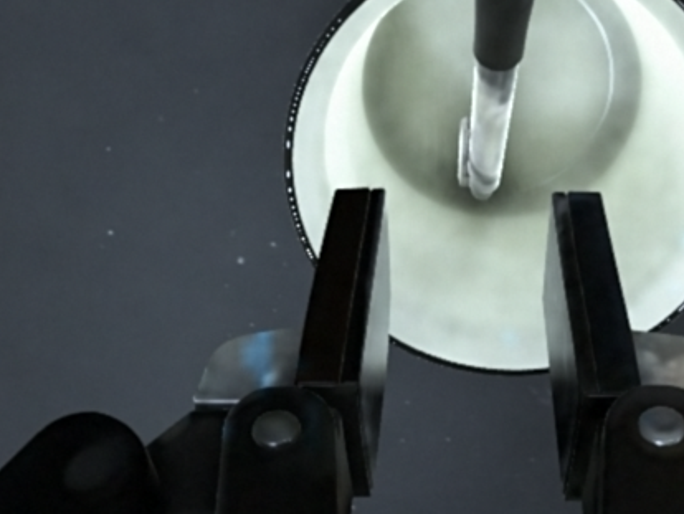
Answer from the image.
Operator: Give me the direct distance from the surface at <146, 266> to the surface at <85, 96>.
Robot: 2.4 in
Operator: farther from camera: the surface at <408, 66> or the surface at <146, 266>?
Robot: the surface at <146, 266>
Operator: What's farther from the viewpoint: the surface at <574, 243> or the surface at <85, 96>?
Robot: the surface at <85, 96>
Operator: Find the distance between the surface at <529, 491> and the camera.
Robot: 12.0 in
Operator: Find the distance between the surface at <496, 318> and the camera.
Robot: 7.6 in
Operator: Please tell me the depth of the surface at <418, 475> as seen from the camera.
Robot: 12.1 in
